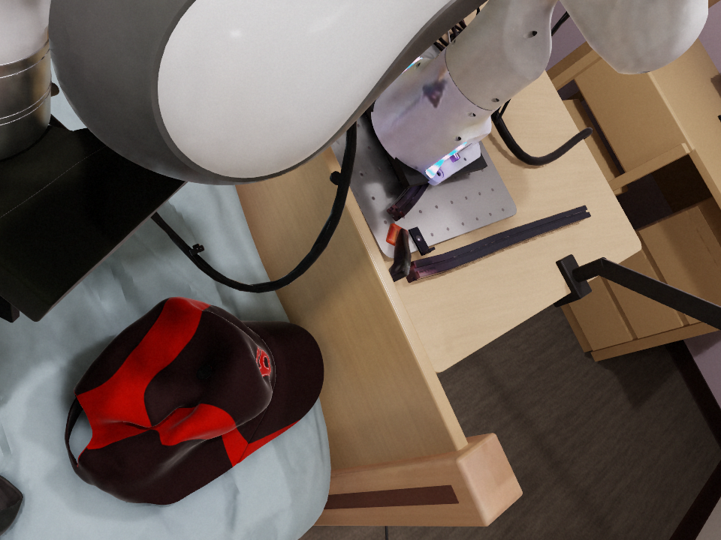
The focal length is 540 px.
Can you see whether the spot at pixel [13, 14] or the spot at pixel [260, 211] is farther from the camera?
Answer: the spot at pixel [260, 211]
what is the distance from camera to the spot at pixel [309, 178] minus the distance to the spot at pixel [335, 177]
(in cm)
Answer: about 21.9 centimeters
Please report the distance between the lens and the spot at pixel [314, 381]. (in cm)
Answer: about 62.8 centimeters
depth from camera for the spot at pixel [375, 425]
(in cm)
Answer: about 61.9 centimeters
